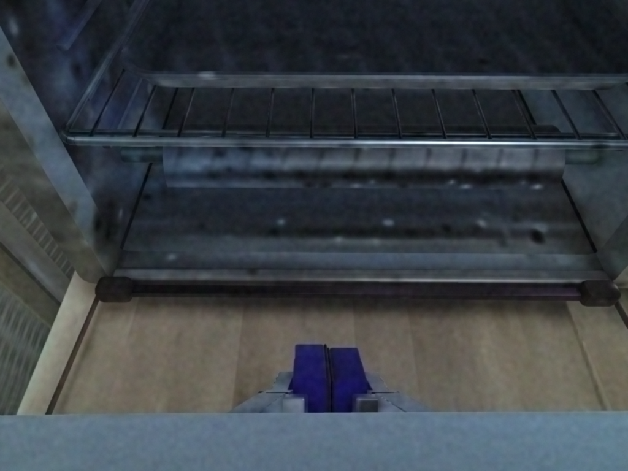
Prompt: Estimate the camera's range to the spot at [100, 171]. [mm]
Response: about 227 millimetres

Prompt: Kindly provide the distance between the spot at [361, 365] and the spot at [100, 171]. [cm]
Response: about 17.9 centimetres

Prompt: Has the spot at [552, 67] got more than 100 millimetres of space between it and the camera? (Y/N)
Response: Y

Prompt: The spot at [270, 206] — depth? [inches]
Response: about 10.6 inches

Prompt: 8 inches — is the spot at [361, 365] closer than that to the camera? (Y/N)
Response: Y

